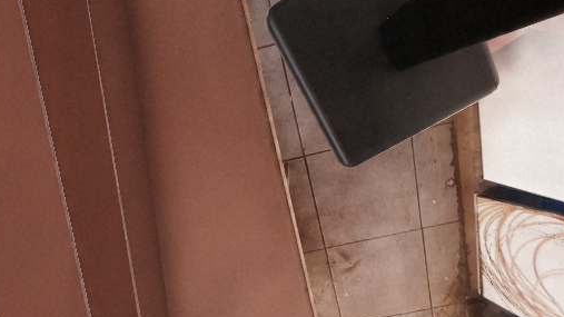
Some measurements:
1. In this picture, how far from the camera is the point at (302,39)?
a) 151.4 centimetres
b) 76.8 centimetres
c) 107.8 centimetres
b) 76.8 centimetres
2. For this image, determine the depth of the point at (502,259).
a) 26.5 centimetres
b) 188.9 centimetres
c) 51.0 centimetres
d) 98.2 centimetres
d) 98.2 centimetres
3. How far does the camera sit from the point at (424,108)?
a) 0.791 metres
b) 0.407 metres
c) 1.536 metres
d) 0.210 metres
a) 0.791 metres
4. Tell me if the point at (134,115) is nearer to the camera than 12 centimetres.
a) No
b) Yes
b) Yes
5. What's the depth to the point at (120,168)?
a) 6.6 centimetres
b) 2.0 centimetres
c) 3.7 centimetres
a) 6.6 centimetres
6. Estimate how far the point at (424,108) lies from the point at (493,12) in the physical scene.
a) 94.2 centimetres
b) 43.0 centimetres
b) 43.0 centimetres
